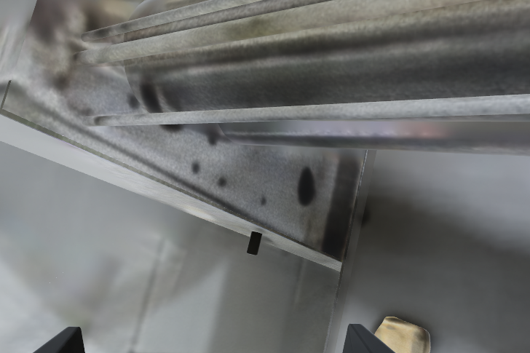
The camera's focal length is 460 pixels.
Could you work out how far sideways the hand needs to shift to line up with the point at (141, 285), in centimeters?
Answer:
left 9.0
In the approach direction, what's the distance between the fingertips and the point at (362, 200), in centimeters?
Answer:
34.4
You're trying to reach the point at (362, 200). Move left or right?
Answer:
right
Give the along-axis distance from the fingertip plane to the point at (141, 285). [centimeters]
Answer:
29.5
